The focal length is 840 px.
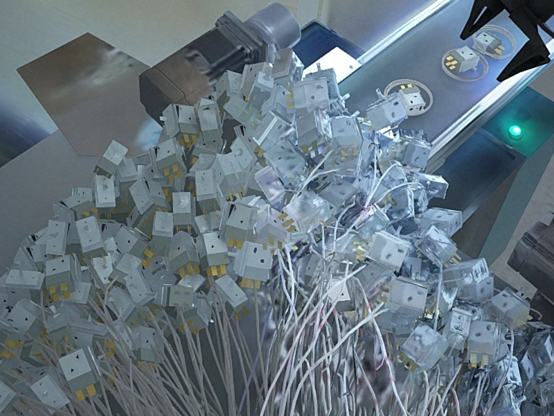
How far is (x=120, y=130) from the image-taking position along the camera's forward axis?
4.302 feet

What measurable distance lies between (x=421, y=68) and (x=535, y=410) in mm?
720

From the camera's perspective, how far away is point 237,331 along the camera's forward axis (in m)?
0.955

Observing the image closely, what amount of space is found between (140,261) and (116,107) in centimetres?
43.9

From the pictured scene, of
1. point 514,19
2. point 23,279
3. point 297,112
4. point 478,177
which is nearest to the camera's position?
point 23,279

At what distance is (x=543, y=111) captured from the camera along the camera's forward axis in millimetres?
1851

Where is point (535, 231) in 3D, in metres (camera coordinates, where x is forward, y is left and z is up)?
(1.109, -0.344, -0.031)

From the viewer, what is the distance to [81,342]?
92.0cm

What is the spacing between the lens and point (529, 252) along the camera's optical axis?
1.105 metres

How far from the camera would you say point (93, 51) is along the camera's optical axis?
1.416 meters

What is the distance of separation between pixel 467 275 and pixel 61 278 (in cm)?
46.5

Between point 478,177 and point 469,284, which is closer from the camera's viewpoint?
point 469,284

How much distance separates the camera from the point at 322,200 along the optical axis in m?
0.969

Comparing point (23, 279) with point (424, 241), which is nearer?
point (23, 279)

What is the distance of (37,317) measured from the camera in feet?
3.003

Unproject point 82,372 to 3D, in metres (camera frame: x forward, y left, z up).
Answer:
(0.890, 0.205, -0.174)

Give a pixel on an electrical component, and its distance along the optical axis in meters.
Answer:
(467,61), 1.507 meters

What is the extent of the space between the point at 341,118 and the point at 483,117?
0.540 meters
